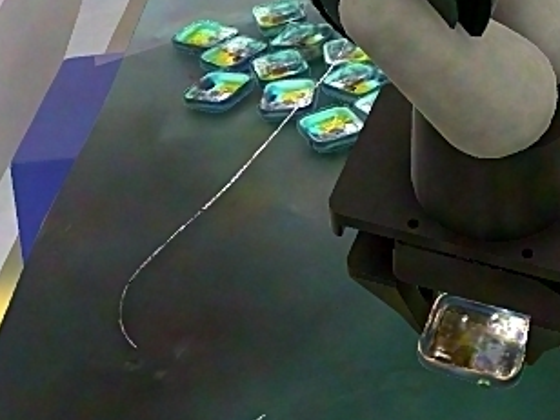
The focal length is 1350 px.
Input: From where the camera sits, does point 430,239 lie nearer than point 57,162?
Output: Yes
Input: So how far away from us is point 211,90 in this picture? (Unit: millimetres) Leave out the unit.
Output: 936
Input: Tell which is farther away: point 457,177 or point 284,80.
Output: point 284,80
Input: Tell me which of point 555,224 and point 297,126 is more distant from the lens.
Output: point 297,126
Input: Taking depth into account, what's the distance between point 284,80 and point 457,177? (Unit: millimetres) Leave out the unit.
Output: 499
